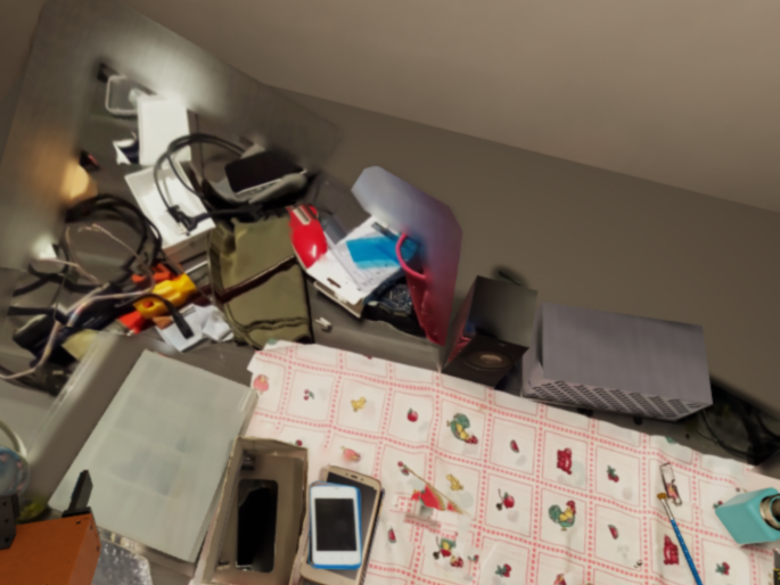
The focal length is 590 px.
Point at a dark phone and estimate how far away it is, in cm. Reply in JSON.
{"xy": [249, 546], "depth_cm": 78.5}
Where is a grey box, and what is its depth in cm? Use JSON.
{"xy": [645, 347], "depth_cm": 85.3}
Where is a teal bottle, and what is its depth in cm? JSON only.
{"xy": [746, 518], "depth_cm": 78.9}
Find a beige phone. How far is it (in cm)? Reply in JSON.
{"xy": [367, 486], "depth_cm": 80.0}
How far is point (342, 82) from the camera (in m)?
1.305
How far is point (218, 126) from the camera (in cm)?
108.9
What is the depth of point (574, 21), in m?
1.032
